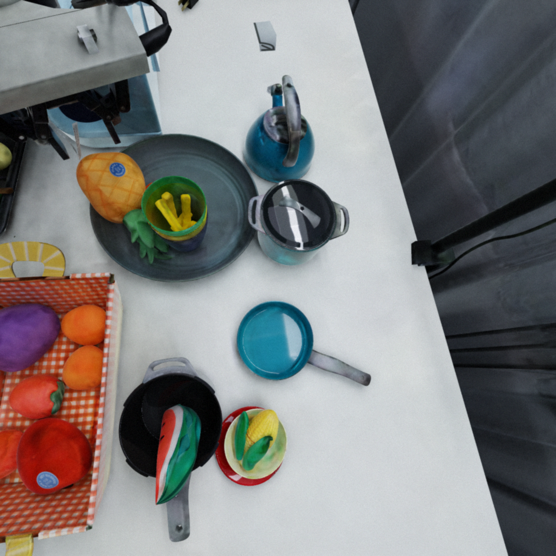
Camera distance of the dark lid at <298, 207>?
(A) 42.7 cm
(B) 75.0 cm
(A)

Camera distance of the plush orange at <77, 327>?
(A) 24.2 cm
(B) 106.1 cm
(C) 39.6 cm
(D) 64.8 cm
(C)

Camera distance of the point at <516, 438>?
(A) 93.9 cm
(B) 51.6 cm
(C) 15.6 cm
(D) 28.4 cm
(A)

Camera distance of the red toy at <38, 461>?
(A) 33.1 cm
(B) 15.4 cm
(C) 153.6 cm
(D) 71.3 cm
(A)

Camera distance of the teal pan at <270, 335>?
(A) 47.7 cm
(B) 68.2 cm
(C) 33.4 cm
(A)

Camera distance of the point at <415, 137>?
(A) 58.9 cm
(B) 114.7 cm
(B)

